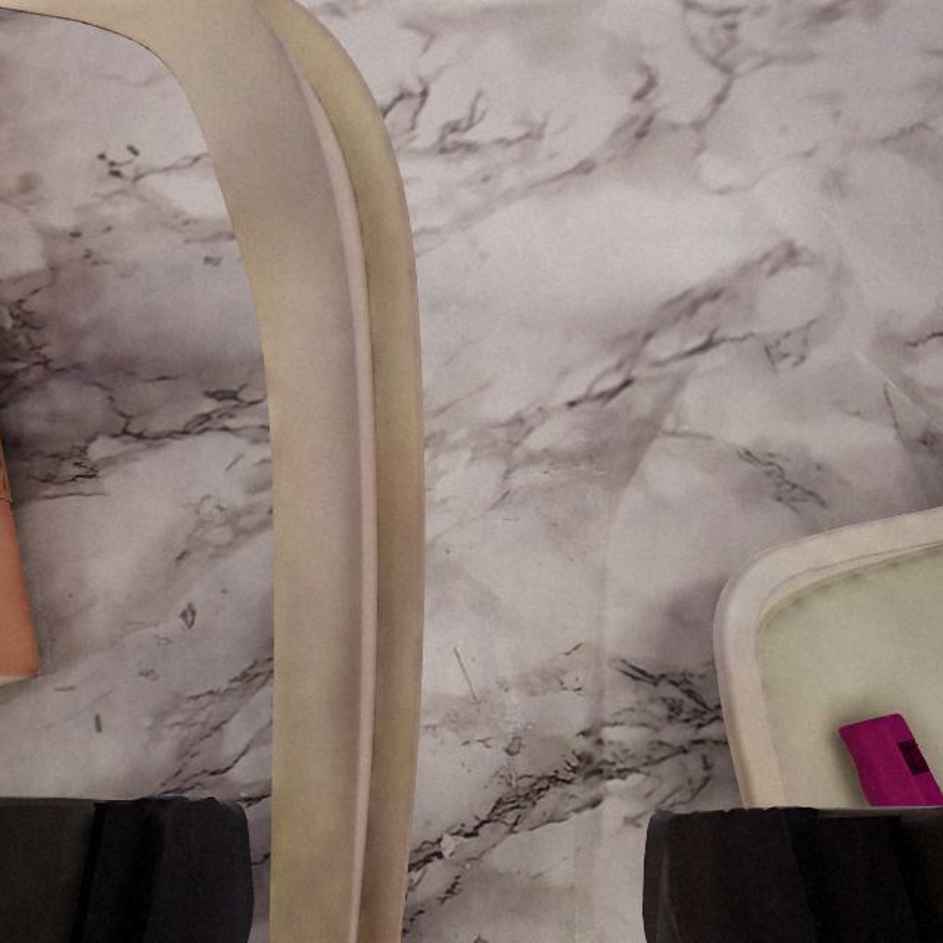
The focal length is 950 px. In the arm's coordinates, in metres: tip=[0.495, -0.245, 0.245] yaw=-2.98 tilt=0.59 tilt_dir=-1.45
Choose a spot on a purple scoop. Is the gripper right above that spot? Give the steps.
Purple scoop: pixel (881, 775)
Going straight down, the gripper lands at: (424, 706)
Gap right in the image: about 0.166 m
Gap up in the image: about -0.023 m
Image right, in the arm's axes = (cos(yaw), sin(yaw)) = (cos(-2.98), sin(-2.98)) = (-0.987, -0.161)
Image up, in the arm's axes = (-sin(yaw), cos(yaw)) = (0.161, -0.987)
Move = gap right * image right + gap up * image up = 0.166 * (-0.987, -0.161) + (-0.023) * (0.161, -0.987) = (-0.168, -0.004) m
New position = tip + move = (0.495, -0.245) + (-0.168, -0.004) = (0.327, -0.249) m
Length of the move = sqrt((-0.168)^2 + (-0.004)^2) = 0.168 m
Lined up (within 0.02 m)? 0.168 >= 0.02, so no
